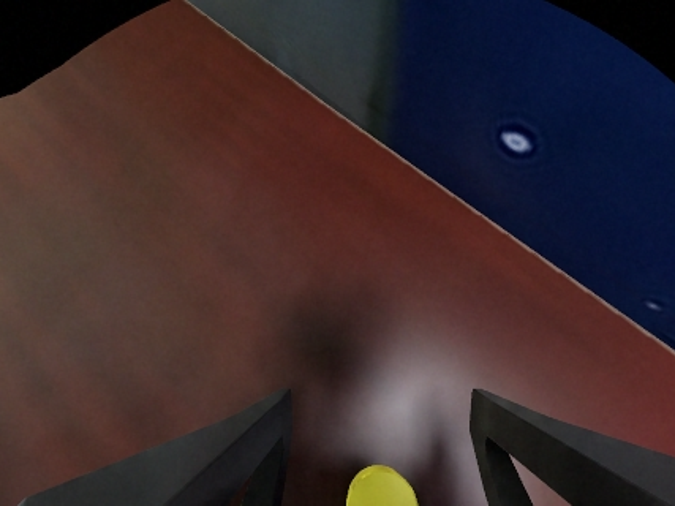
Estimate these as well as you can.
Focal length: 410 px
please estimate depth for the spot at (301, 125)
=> The camera's distance to the spot at (301, 125) comes out to 9.5 inches.
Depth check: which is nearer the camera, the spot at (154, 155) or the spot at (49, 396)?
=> For the spot at (154, 155) versus the spot at (49, 396), closer to the camera is the spot at (49, 396).
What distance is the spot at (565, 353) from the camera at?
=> The spot at (565, 353) is at a depth of 7.2 inches.
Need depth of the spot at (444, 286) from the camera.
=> The image puts the spot at (444, 286) at a depth of 7.8 inches.
